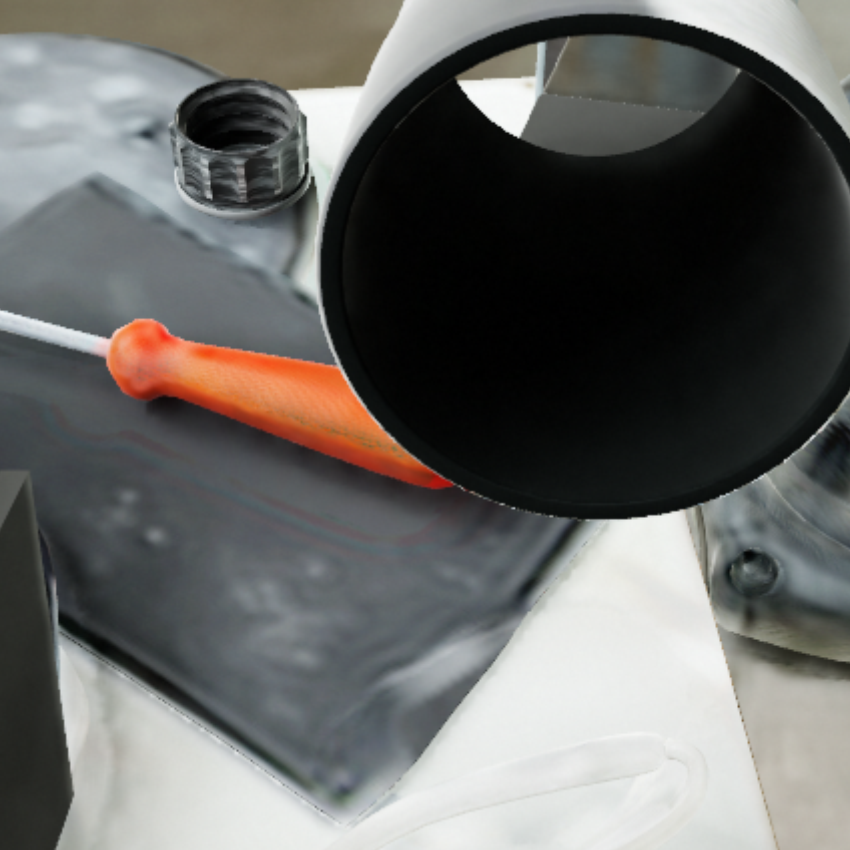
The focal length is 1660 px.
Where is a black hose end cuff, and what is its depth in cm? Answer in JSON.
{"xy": [249, 191], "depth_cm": 54.6}
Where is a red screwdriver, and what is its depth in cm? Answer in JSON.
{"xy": [319, 401], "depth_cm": 46.1}
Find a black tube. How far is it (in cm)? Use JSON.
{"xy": [606, 341], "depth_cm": 18.4}
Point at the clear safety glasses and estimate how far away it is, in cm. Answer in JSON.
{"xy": [678, 768], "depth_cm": 38.5}
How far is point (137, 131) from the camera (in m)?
0.59
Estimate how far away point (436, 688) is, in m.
0.43
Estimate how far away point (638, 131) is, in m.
0.24
